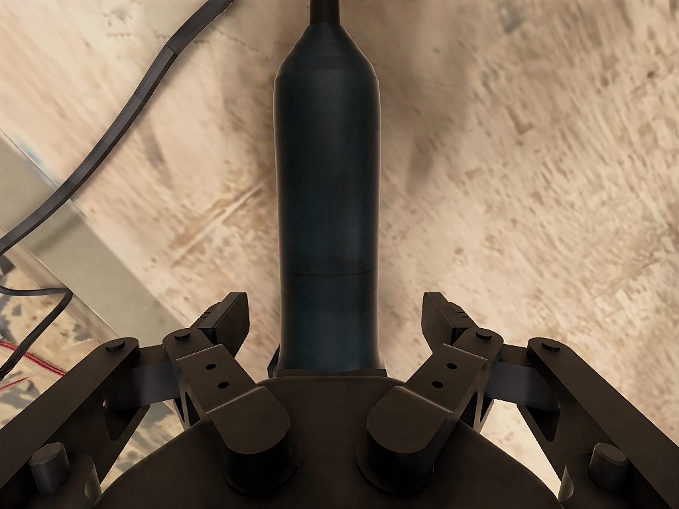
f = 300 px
**Is the black cord at (167,57) nearer to the point the photo was taken from than the dark angle grinder at (311,120)?**
nope

**Give me the direct distance from the dark angle grinder at (311,120) to the black cord at (167,57). [centimeters] Just the number.**
10.7

**Which lies at a shorter distance from the camera: the surface at (546,66) or the surface at (293,234)?**
surface at (293,234)

**Check which of the surface at (460,143) and the surface at (333,65) is farther from the camera.**
surface at (460,143)

**what is distance between the surface at (460,143) and the surface at (293,234)
[centimeters] Just the number.**
12.6

**Depth of the surface at (45,235) from the viewer? [centimeters] Just the number.**
22.8

**Measure the surface at (333,65) to the surface at (546,66), straight line. [centimeters] Just the number.**
14.0

**Which one is deeper in the image, the surface at (458,381) or the surface at (669,181)?**
surface at (669,181)

